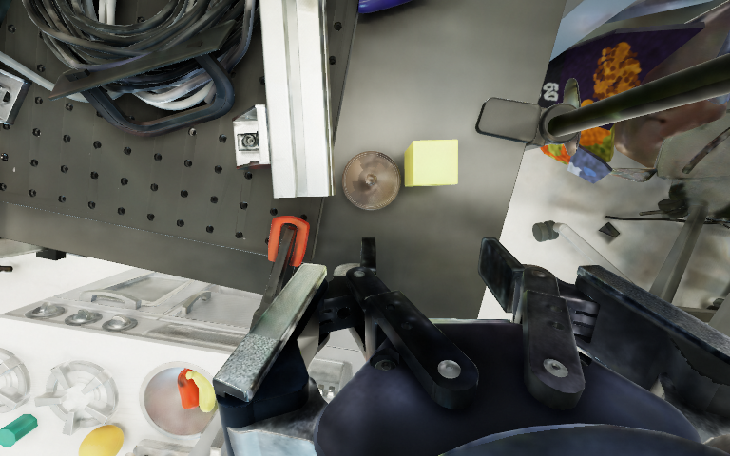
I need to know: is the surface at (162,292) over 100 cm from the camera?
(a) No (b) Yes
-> a
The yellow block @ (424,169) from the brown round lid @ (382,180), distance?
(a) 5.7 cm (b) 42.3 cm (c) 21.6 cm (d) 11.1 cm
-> a
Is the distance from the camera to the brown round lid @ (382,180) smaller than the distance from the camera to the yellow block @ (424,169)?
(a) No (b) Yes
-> a
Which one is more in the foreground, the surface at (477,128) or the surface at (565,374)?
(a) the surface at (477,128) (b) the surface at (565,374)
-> b
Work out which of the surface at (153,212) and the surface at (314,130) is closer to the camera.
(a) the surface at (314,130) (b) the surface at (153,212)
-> a
